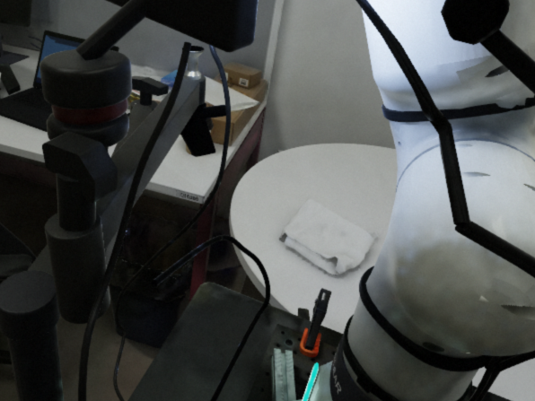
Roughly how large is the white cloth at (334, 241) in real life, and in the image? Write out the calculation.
Physical size ~ 17.7 cm
Endpoints: (293, 217), (363, 259)
Apparent size = sqrt((363 - 293)**2 + (259 - 217)**2) = 82 px
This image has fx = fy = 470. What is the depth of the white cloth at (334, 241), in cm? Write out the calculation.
Distance = focal length * physical size / apparent size = 470 * 17.7 / 82 = 101.5 cm
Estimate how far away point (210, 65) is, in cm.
183.3
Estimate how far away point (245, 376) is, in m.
0.628
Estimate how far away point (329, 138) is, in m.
1.851
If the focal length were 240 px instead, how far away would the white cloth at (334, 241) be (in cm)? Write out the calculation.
Distance = focal length * physical size / apparent size = 240 * 17.7 / 82 = 51.8 cm
